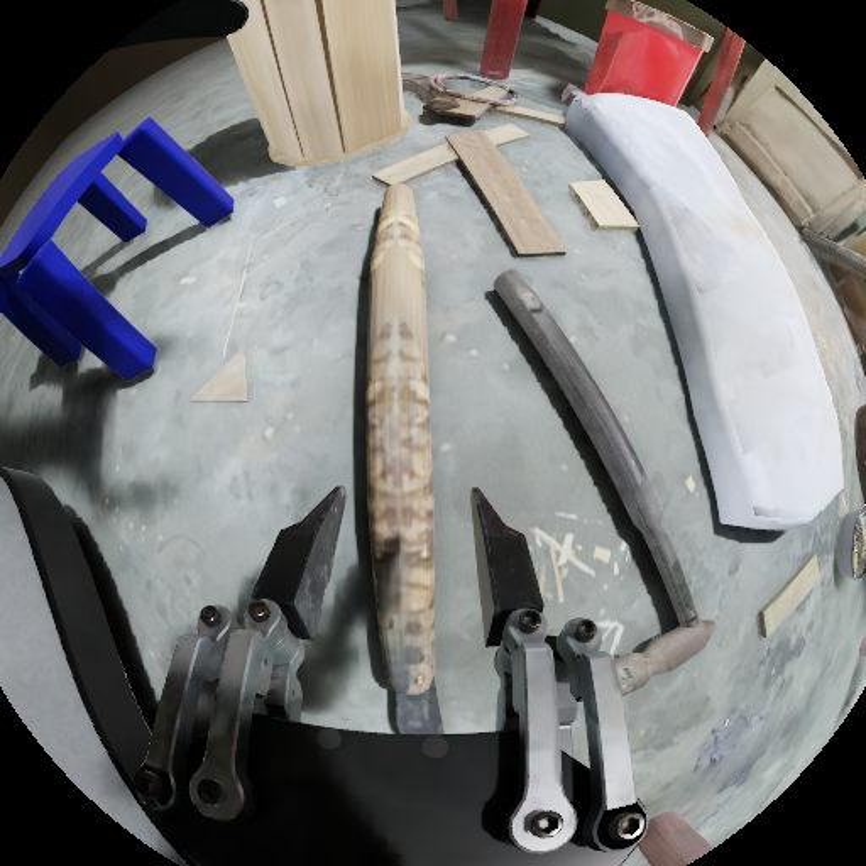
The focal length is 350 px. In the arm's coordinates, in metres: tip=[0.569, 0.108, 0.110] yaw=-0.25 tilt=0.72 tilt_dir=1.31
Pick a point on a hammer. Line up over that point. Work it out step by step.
Hammer: at (553, 352)
Going straight down, the gripper lands at: (415, 496)
Error right in the image ≈ 0.093 m
Error up in the image ≈ 0.095 m
Image right, in the arm's axes = (cos(yaw), sin(yaw)) = (cos(-0.25), sin(-0.25)) = (0.969, -0.247)
Image up, in the arm's axes = (-sin(yaw), cos(yaw)) = (0.247, 0.969)
Move = error right × image right + error up × image up = 0.093 × (0.969, -0.247) + 0.095 × (0.247, 0.969) = (0.114, 0.069) m
Target = tip + move = (0.569, 0.108) + (0.114, 0.069) = (0.683, 0.177) m
Length of the move = √(0.114² + 0.069²) = 0.133 m
Lined up before moving (within 0.02 m)? 0.133 ≥ 0.02, so no
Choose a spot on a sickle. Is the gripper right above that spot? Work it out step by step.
Sickle: at (388, 425)
Going straight down, the gripper lands at: (415, 496)
Error right in the image ≈ -0.015 m
Error up in the image ≈ 0.040 m
Image right, in the arm's axes = (cos(yaw), sin(yaw)) = (cos(-0.25), sin(-0.25)) = (0.969, -0.247)
Image up, in the arm's axes = (-sin(yaw), cos(yaw)) = (0.247, 0.969)
Move = error right × image right + error up × image up = -0.015 × (0.969, -0.247) + 0.040 × (0.247, 0.969) = (-0.005, 0.042) m
Target = tip + move = (0.569, 0.108) + (-0.005, 0.042) = (0.564, 0.150) m
Length of the move = √((-0.005)² + 0.042²) = 0.042 m
Lined up (within 0.02 m)? 0.042 ≥ 0.02, so no
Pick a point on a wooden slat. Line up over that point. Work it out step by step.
Wooden slat: at (531, 230)
Going straight down, the gripper lands at: (415, 496)
Error right in the image ≈ 0.100 m
Error up in the image ≈ 0.228 m
Image right, in the arm's axes = (cos(yaw), sin(yaw)) = (cos(-0.25), sin(-0.25)) = (0.969, -0.247)
Image up, in the arm's axes = (-sin(yaw), cos(yaw)) = (0.247, 0.969)
Move = error right × image right + error up × image up = 0.100 × (0.969, -0.247) + 0.228 × (0.247, 0.969) = (0.153, 0.196) m
Target = tip + move = (0.569, 0.108) + (0.153, 0.196) = (0.722, 0.304) m
Length of the move = √(0.153² + 0.196²) = 0.249 m
Lined up before moving (within 0.02 m)? 0.249 ≥ 0.02, so no
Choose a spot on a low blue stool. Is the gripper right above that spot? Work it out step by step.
Low blue stool: at (83, 312)
Going straight down, the gripper lands at: (415, 496)
Error right in the image ≈ -0.253 m
Error up in the image ≈ 0.116 m
Image right, in the arm's axes = (cos(yaw), sin(yaw)) = (cos(-0.25), sin(-0.25)) = (0.969, -0.247)
Image up, in the arm's axes = (-sin(yaw), cos(yaw)) = (0.247, 0.969)
Move = error right × image right + error up × image up = -0.253 × (0.969, -0.247) + 0.116 × (0.247, 0.969) = (-0.217, 0.175) m
Target = tip + move = (0.569, 0.108) + (-0.217, 0.175) = (0.352, 0.283) m
Length of the move = √((-0.217)² + 0.175²) = 0.279 m
Lined up (within 0.02 m)? 0.279 ≥ 0.02, so no
